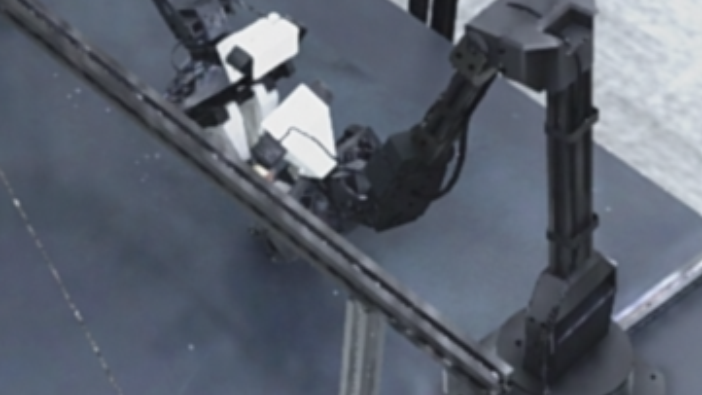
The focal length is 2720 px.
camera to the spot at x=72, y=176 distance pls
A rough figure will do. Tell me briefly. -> 2.7m from the camera.
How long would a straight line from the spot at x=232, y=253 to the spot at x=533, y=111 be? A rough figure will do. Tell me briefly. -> Around 0.4m, point to point.
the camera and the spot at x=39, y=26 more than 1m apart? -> yes
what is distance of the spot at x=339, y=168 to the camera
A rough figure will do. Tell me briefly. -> Around 2.5m.
